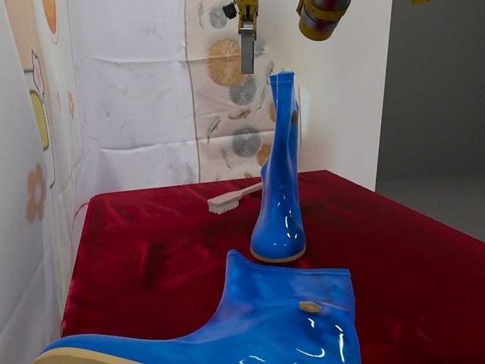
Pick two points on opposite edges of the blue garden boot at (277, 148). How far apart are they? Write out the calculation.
Real span ≈ 27.3 cm
Edge pixels: (277, 72), (277, 262)
Span in the image = 262 − 72 = 190 px
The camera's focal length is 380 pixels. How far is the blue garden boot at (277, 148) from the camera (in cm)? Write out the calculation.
Depth = focal length × real span ÷ span in the image = 380 × 27.3 ÷ 190 = 54.6 cm
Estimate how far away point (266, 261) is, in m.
0.529
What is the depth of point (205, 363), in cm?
27.6
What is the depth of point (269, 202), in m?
0.602
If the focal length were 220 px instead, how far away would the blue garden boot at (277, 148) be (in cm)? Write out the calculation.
Depth = focal length × real span ÷ span in the image = 220 × 27.3 ÷ 190 = 31.6 cm
